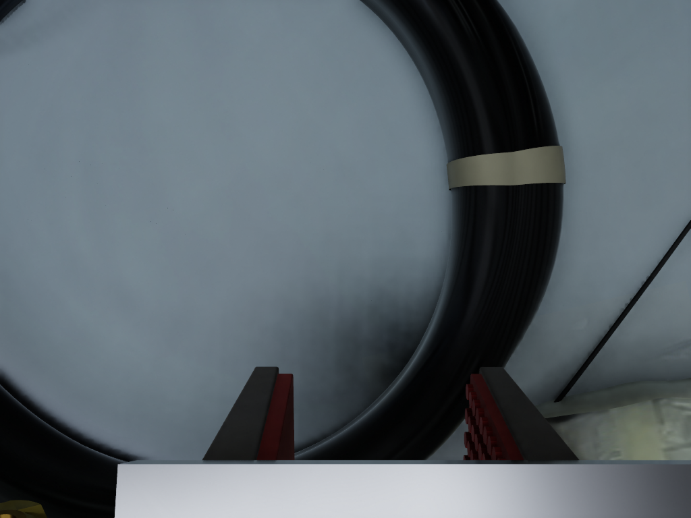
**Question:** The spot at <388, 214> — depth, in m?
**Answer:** around 0.345m

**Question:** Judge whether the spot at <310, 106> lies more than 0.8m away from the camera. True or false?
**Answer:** false

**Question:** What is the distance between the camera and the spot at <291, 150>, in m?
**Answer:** around 0.344m

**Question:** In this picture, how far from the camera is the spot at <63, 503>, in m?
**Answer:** around 0.301m

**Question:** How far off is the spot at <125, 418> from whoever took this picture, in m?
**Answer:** around 0.349m

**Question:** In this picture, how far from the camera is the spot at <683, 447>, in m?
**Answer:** around 0.315m

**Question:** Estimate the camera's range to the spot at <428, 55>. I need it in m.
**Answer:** around 0.307m

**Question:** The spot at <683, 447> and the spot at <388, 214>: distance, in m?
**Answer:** around 0.162m

